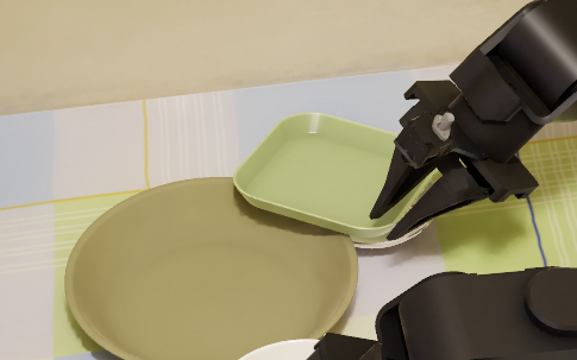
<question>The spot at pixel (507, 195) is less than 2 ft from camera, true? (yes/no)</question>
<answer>no</answer>
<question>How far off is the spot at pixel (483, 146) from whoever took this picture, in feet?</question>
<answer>approximately 5 ft</answer>
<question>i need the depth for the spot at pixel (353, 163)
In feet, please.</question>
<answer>approximately 5 ft</answer>
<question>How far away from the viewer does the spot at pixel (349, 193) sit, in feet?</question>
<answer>approximately 5 ft</answer>
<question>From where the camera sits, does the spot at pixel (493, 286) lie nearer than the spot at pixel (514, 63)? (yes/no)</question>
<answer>yes</answer>
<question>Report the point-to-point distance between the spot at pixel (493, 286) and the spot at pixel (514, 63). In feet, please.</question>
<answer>approximately 1 ft</answer>
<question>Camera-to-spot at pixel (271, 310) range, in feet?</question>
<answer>approximately 5 ft</answer>
